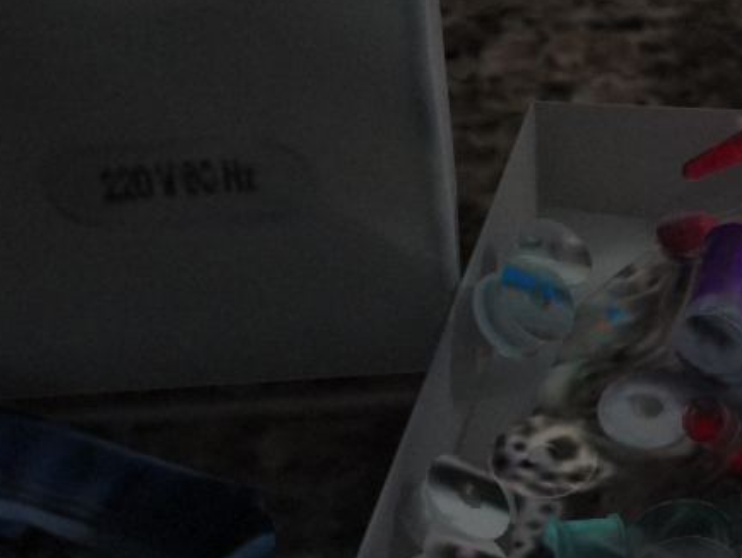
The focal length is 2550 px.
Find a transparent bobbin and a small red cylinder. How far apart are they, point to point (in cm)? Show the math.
Transparent bobbin: pixel (664, 541), depth ≈ 47.2 cm
Small red cylinder: pixel (708, 420), depth ≈ 49.6 cm
Gap across the image ≈ 2.4 cm
Depth gap = 49.6 − 47.2 = 2.4 cm
Straight-line distance = √(gap across the image² + depth gap²) = √(2.4² + 2.4²) = 3.4 cm
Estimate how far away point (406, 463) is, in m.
0.49
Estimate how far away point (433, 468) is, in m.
0.49
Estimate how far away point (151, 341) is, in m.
0.53
